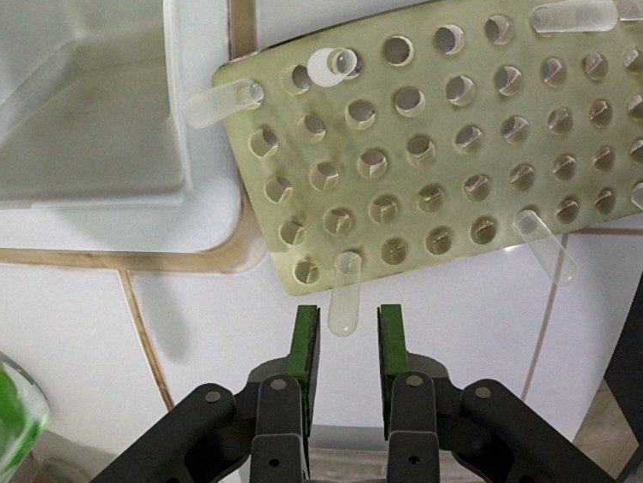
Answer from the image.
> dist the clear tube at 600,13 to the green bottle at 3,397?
Approx. 18.0 inches.
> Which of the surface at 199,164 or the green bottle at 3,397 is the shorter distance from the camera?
The surface at 199,164.
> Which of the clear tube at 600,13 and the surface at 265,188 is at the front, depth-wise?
The clear tube at 600,13.
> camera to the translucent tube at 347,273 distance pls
Approx. 6.9 inches.
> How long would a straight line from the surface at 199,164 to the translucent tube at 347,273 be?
Approx. 3.8 inches.
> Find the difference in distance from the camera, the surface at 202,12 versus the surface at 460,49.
Approx. 1.0 inches.
